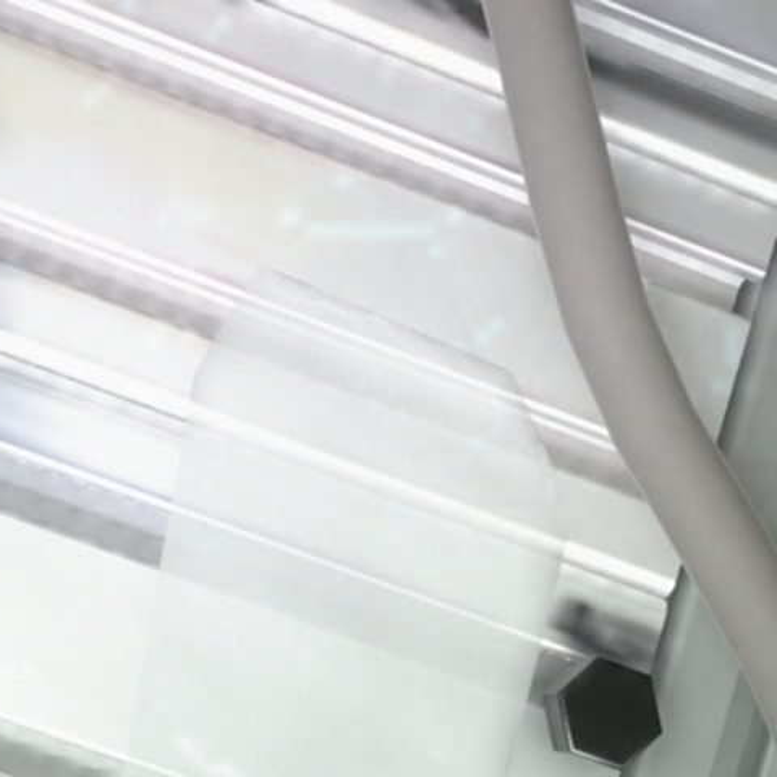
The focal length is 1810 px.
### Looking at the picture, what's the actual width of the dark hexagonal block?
2.1 centimetres

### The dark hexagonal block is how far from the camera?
31.1 centimetres

